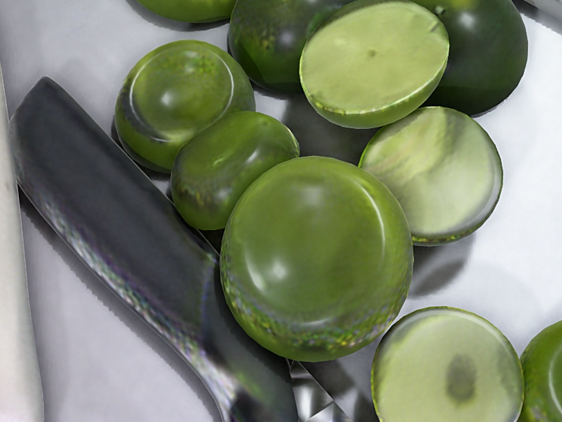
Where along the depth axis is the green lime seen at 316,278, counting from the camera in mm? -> 321
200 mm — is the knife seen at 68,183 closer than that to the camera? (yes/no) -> no
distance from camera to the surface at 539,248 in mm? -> 353
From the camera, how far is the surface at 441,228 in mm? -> 330
